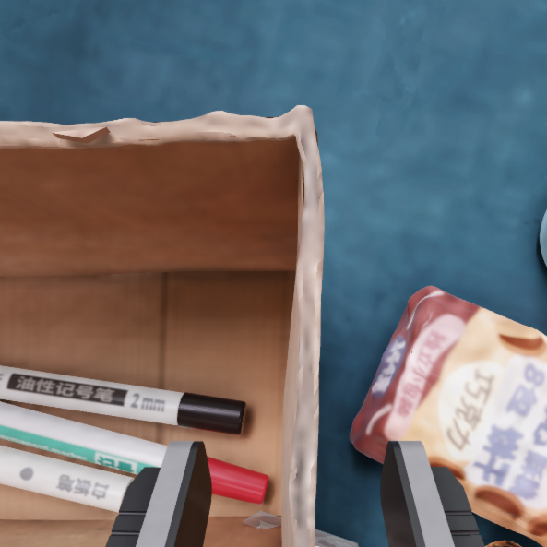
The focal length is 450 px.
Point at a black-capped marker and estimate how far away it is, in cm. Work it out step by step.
Location: (130, 406)
Edge pixels: (62, 408), (67, 375)
Apparent span = √((67 − 62)² + (408 − 375)²) = 33 px
Actual span ≈ 1.6 cm
Distance from the camera = focal length × actual span / apparent span = 450 × 1.6 / 33 = 21.8 cm
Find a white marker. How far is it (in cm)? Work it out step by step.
Location: (85, 444)
Edge pixels: (56, 452), (65, 418)
Apparent span = √((65 − 56)² + (452 − 418)²) = 35 px
Actual span ≈ 1.6 cm
Distance from the camera = focal length × actual span / apparent span = 450 × 1.6 / 35 = 20.6 cm
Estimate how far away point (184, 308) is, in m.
0.225
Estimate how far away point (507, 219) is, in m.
0.227
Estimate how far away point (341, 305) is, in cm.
22.9
